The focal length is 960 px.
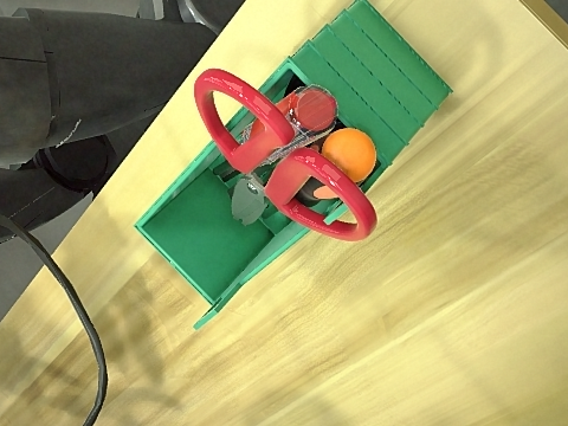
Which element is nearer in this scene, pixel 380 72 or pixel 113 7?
pixel 380 72

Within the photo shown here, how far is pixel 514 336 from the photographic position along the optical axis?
517 mm

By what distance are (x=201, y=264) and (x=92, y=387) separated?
29.9 centimetres

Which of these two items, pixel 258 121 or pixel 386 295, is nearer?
pixel 258 121

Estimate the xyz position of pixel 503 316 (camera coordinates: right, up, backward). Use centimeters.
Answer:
(11.7, -5.5, -51.3)

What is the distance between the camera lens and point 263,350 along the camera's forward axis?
636 millimetres

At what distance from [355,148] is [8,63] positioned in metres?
0.378

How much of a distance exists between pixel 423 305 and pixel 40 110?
1.038 feet

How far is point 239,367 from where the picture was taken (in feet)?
2.165

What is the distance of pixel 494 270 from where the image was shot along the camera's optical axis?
19.66 inches

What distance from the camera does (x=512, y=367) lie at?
530mm

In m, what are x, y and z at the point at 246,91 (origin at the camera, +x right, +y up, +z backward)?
(-0.014, 0.047, -0.369)

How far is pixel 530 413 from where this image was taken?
0.542m

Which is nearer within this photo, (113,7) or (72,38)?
(72,38)

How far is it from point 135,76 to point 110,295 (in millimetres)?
175

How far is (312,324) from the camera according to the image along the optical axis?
1.956ft

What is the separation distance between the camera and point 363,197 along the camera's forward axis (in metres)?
0.374

